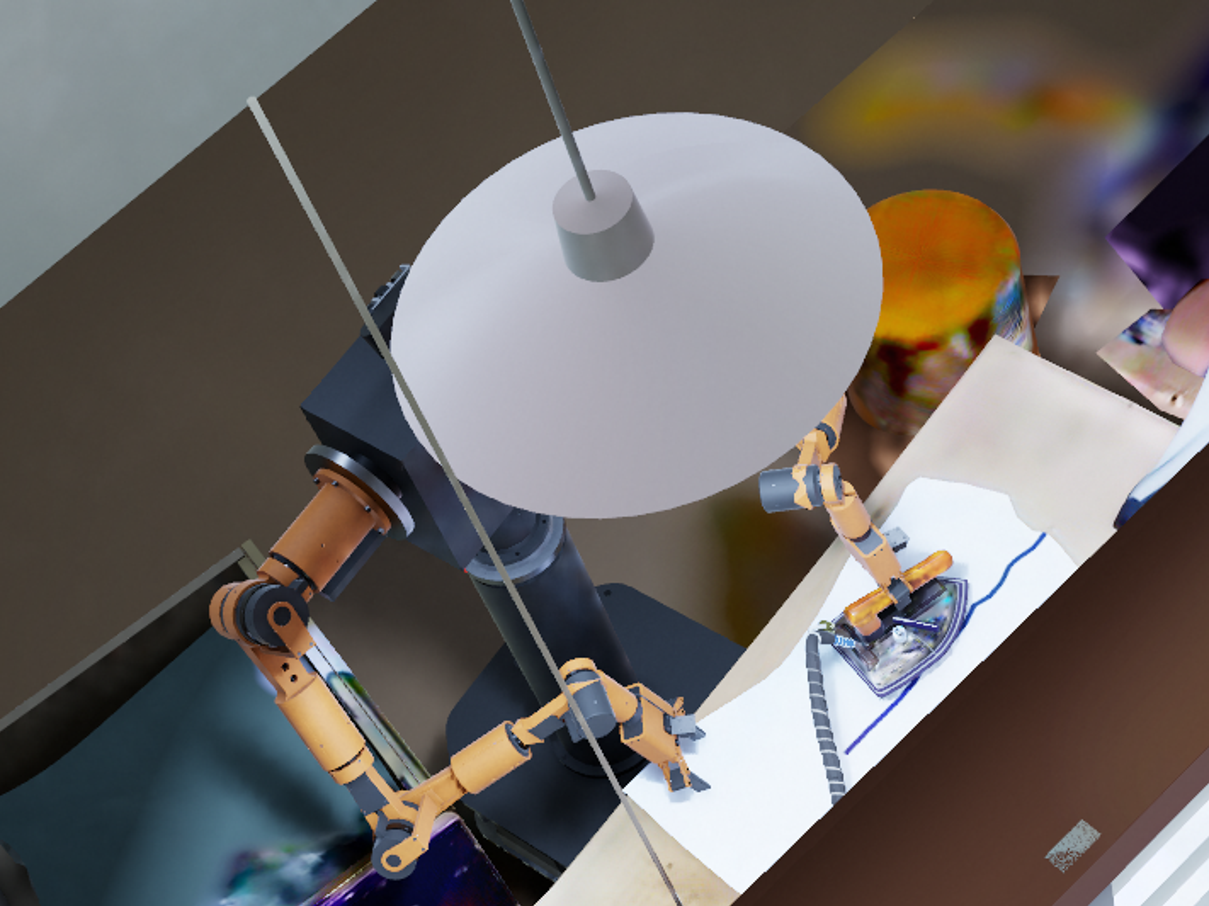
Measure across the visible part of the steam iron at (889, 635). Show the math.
Real span ≈ 20.1 cm
Opposite edges: (846, 662), (967, 589)
Span in the image = sqrt((967 - 846)^2 + (662 - 589)^2) = 141 px
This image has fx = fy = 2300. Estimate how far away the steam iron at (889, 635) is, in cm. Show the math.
Depth = focal length * real span / span in the image = 2300 * 20.1 / 141 = 327.9 cm
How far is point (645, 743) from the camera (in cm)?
311.8
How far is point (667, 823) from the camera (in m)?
3.233
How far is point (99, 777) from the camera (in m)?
3.386
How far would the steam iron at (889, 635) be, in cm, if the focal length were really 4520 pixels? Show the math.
Depth = focal length * real span / span in the image = 4520 * 20.1 / 141 = 644.3 cm
